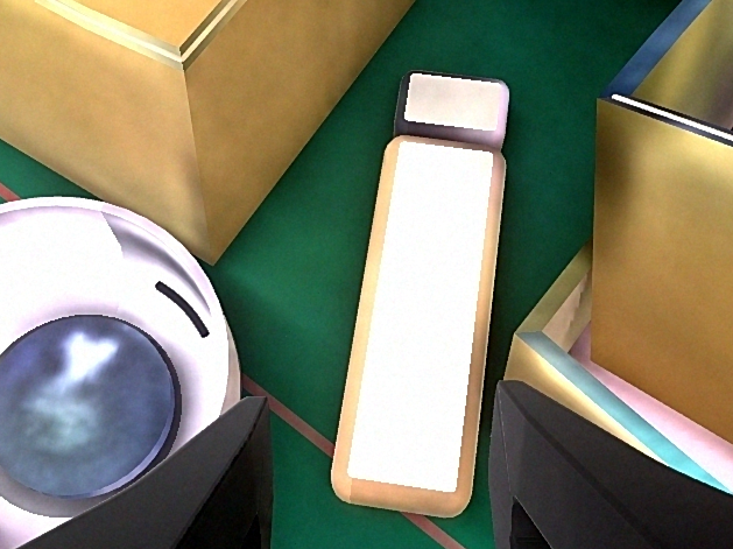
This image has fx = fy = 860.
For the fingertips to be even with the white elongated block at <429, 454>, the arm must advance 0.035 m.
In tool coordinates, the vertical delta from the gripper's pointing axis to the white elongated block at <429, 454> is 0.031 m down.
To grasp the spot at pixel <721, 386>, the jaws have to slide right.
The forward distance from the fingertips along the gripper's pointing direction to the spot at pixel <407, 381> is 0.046 m.
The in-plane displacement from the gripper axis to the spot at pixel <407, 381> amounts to 0.006 m right and 0.023 m down.
